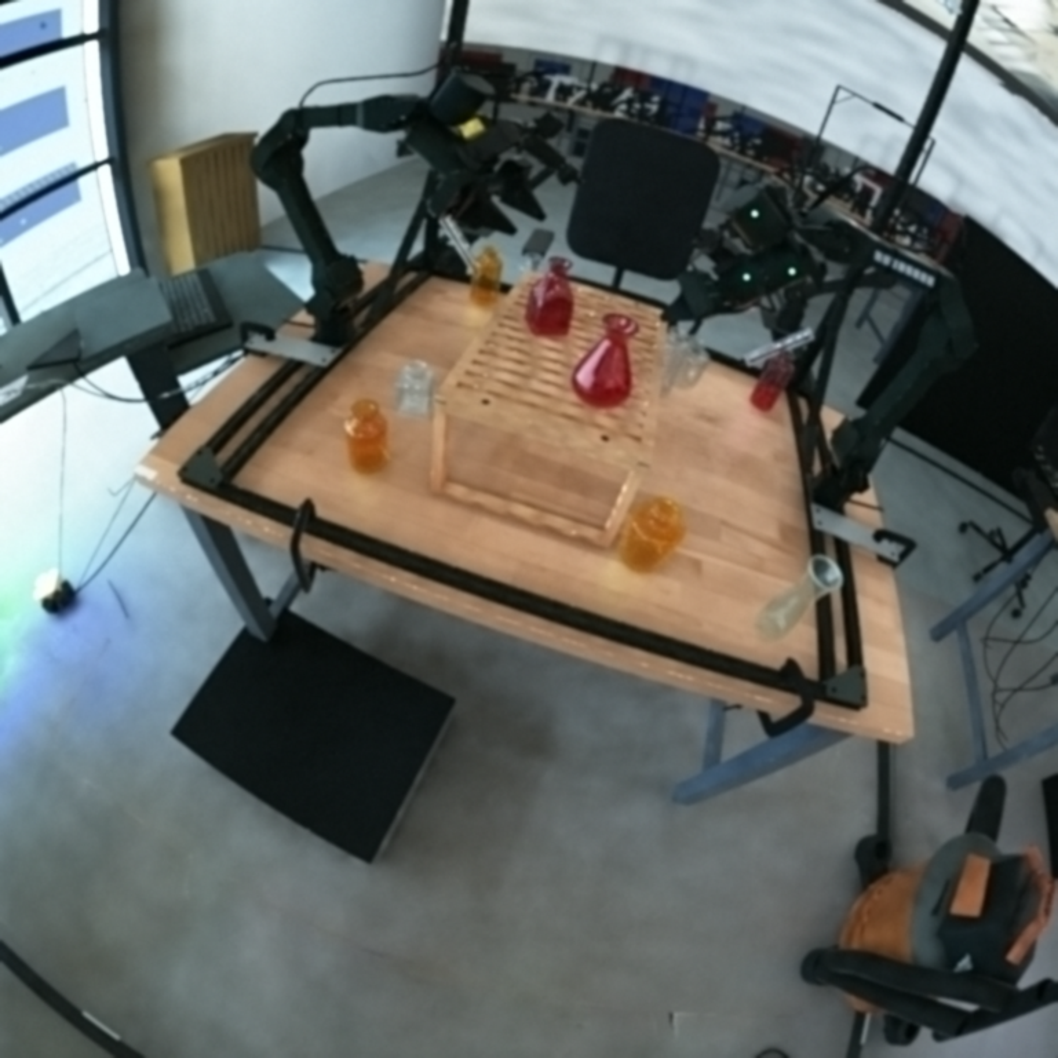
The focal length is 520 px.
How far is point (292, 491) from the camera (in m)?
0.649
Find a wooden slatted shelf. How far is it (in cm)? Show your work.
Position in the image: (451, 386)
Opposite edges: (452, 370), (655, 435)
Span in the image = sqrt((655 - 452)^2 + (435 - 370)^2) = 213 px
True span: about 25.0 cm
Depth = focal length * true span / span in the image = 520 * 25.0 / 213 = 61.0 cm
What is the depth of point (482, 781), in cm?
114.4
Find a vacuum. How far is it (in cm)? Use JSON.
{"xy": [937, 931], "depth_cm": 59.0}
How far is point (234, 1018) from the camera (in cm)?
64.6
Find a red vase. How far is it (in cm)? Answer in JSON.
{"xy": [770, 387], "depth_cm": 92.1}
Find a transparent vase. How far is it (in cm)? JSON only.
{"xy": [792, 612], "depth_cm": 57.3}
